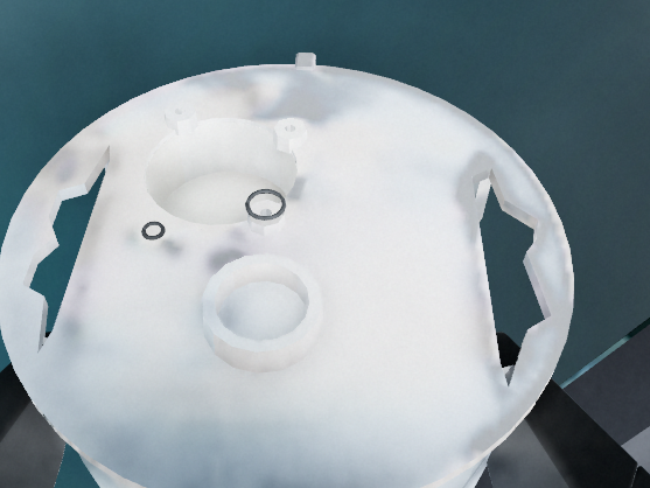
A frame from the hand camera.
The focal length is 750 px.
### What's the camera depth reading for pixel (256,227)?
12.0 cm

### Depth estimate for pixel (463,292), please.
11.5 cm

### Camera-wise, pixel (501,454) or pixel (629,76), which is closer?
pixel (501,454)

